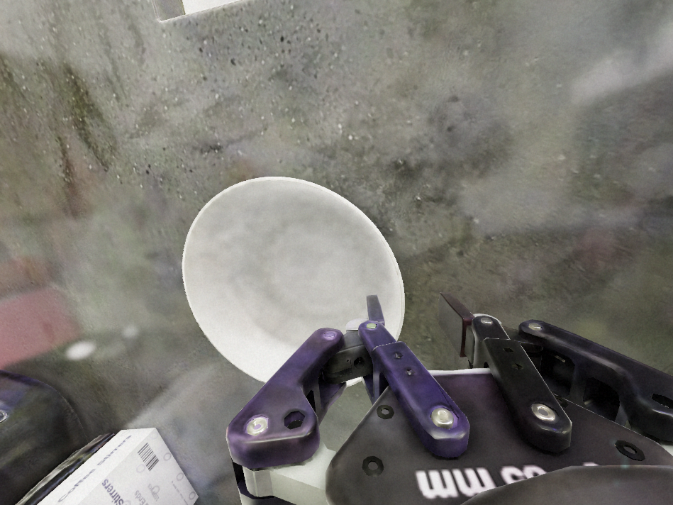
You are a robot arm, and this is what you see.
Operator: How far is pixel x=480, y=69 laterally from where the fingertips are, in centimetres?
Robot: right 5.6
Operator: How far is pixel x=169, y=64 laterally from where the fingertips are, in centimetres?
Robot: left 18.3
Operator: How far is pixel x=560, y=262 laterally from where the fingertips are, in centimetres?
Robot: right 13.4
Operator: Still short of pixel x=169, y=64 after the jaws advance 7.4 centimetres straight ahead? (Y/N)
Robot: Y
Operator: fingertips to pixel x=560, y=262, forward component along the gripper's pointing direction only, in centimetres? Digits only.
Robot: 5.1
Operator: How far forward must the end effector still travel before its fingertips draw even with pixel x=480, y=69, in centimetres? Digits only.
Robot: 6.0
